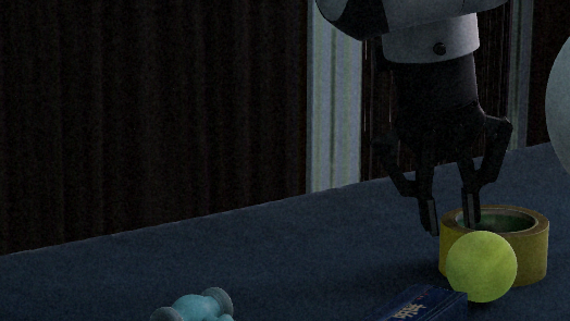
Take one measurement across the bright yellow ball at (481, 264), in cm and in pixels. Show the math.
Physical span ≈ 6.4 cm
Endpoints: (481, 230), (481, 302)
Apparent span = 302 − 230 = 72 px
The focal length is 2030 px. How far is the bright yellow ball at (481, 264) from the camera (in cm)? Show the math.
Distance = focal length × physical span ÷ apparent span = 2030 × 6.4 ÷ 72 = 180.4 cm
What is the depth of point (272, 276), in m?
1.905
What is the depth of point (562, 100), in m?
1.085
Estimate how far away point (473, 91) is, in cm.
185.0
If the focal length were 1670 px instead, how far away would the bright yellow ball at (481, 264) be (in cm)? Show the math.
Distance = focal length × physical span ÷ apparent span = 1670 × 6.4 ÷ 72 = 148.4 cm
